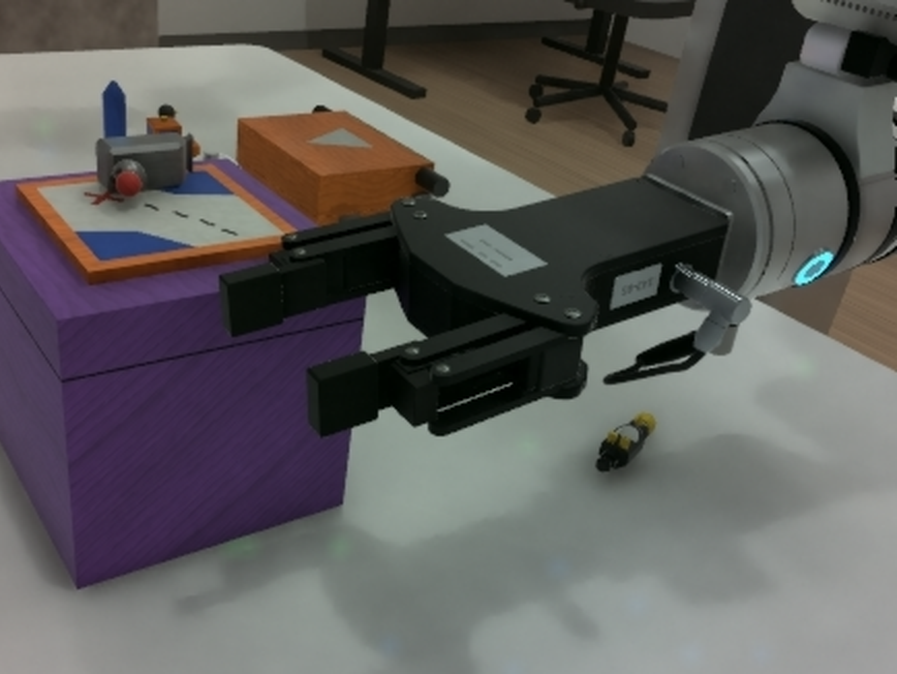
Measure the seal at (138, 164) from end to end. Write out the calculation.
True size ≈ 3.8 cm
Opposite edges: (97, 168), (191, 160)
Size in pixels = √((191 − 97)² + (168 − 160)²) = 94 px
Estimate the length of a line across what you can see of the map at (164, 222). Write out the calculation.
True size ≈ 8.2 cm
Opposite edges: (47, 235), (272, 212)
Size in pixels = √((272 − 47)² + (235 − 212)²) = 226 px
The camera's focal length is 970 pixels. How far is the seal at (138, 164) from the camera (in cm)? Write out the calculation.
Distance from the camera = focal length × true size / size in pixels = 970 × 3.8 / 94 = 39.2 cm
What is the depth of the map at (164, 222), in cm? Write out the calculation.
Distance from the camera = focal length × true size / size in pixels = 970 × 8.2 / 226 = 35.2 cm
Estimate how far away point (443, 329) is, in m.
0.275
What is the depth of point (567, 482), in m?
0.435
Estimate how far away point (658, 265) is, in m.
0.287
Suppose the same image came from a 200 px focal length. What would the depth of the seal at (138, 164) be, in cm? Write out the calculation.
Distance from the camera = focal length × true size / size in pixels = 200 × 3.8 / 94 = 8.1 cm
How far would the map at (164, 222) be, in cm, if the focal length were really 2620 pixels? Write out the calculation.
Distance from the camera = focal length × true size / size in pixels = 2620 × 8.2 / 226 = 95.1 cm
